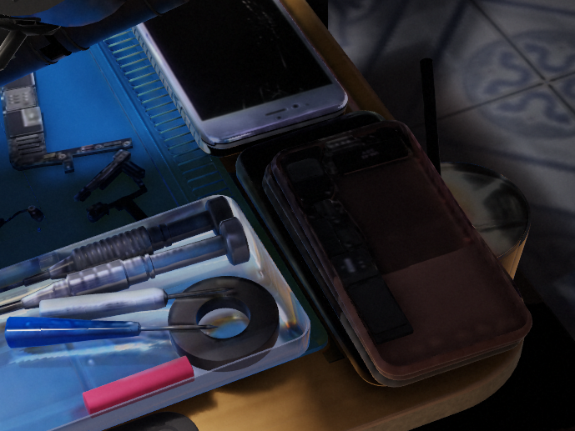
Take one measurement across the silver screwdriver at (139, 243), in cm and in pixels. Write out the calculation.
Actual span ≈ 9.7 cm
Edge pixels: (25, 286), (231, 210)
Apparent span = sqrt((231 - 25)^2 + (286 - 210)^2) = 220 px
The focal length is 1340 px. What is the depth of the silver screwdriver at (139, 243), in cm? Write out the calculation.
Depth = focal length * actual span / apparent span = 1340 * 9.7 / 220 = 59.1 cm
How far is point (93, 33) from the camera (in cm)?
49.6
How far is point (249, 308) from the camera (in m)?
0.566
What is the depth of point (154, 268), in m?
0.583
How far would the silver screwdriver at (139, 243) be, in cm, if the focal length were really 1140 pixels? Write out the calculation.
Depth = focal length * actual span / apparent span = 1140 * 9.7 / 220 = 50.3 cm
